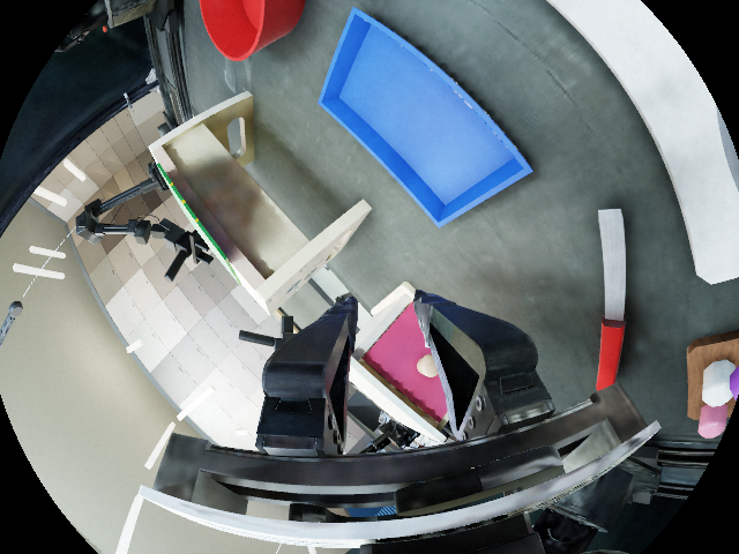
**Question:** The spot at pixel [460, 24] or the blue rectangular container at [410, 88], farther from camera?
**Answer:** The farther one is the blue rectangular container at [410, 88].

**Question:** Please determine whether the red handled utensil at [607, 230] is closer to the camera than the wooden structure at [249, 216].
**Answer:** Yes

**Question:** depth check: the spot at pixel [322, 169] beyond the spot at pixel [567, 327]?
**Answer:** Yes

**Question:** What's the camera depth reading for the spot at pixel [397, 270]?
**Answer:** Close to 11.5 in.

